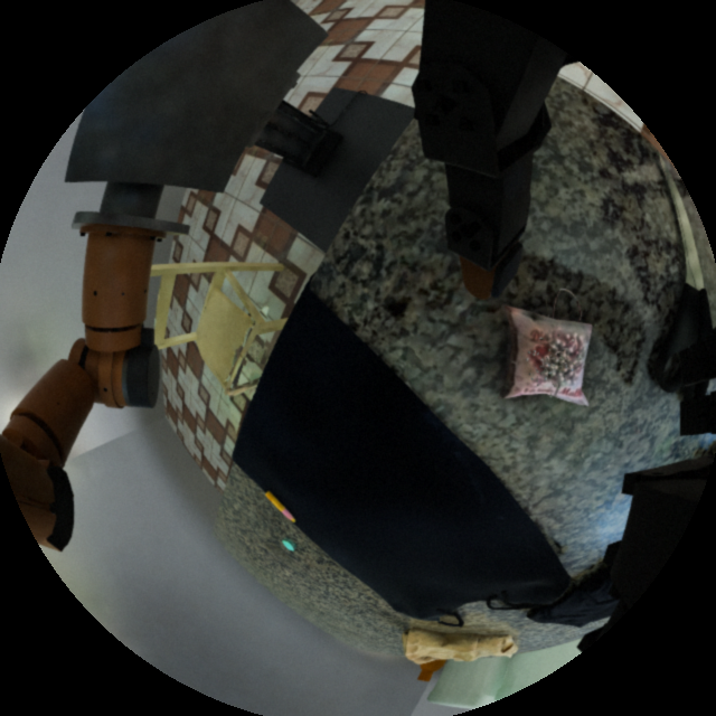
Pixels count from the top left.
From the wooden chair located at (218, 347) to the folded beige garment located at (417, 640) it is 127.2 cm.
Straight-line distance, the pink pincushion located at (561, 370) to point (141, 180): 49.5 cm.
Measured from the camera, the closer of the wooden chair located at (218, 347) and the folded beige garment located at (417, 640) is the folded beige garment.
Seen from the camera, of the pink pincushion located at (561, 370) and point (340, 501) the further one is point (340, 501).
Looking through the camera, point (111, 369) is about 28.1 cm away.
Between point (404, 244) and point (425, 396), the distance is 12.5 cm.
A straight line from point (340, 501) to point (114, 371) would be 41.5 cm long.
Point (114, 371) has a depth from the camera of 28.7 cm.
